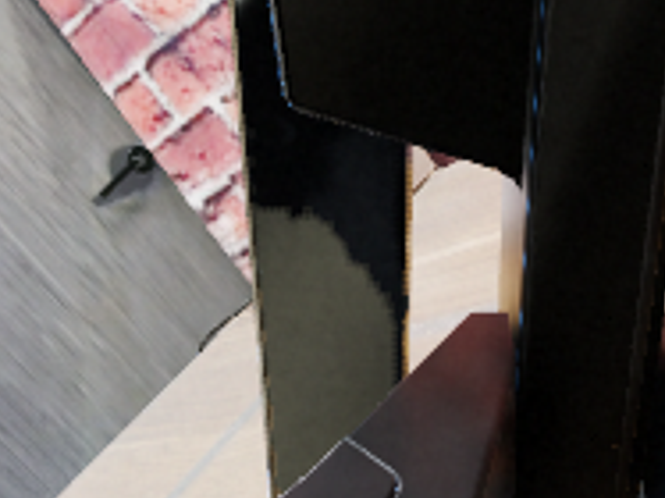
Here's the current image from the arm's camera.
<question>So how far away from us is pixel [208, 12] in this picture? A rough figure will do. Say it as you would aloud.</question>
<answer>one hundred three centimetres</answer>
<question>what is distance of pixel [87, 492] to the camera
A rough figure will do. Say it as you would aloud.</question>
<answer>eighty-five centimetres</answer>
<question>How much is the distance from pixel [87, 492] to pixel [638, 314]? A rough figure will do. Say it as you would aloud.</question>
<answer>eighty-one centimetres</answer>
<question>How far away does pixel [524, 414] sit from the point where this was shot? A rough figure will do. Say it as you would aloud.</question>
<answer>nine centimetres</answer>
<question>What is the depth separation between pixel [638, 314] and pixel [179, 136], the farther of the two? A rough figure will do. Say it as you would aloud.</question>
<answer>one hundred nine centimetres</answer>
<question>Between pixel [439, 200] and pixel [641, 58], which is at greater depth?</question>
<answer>pixel [439, 200]</answer>
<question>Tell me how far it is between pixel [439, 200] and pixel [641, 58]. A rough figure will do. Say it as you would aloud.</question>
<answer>eighty-two centimetres</answer>
